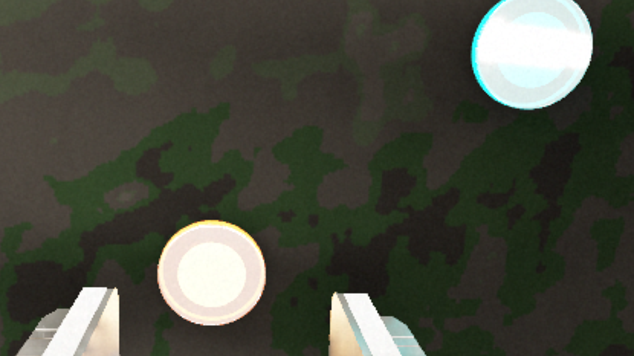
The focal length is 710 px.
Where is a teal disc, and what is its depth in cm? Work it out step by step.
Pixel: (515, 35)
Endpoints: (472, 48), (592, 48)
Size in the image = 592 − 472 = 120 px
Actual size ≈ 3.0 cm
Depth = focal length × actual size ÷ size in the image = 710 × 3.0 ÷ 120 = 17.8 cm
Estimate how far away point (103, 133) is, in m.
0.187
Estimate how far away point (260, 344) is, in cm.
20.2
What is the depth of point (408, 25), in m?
0.180
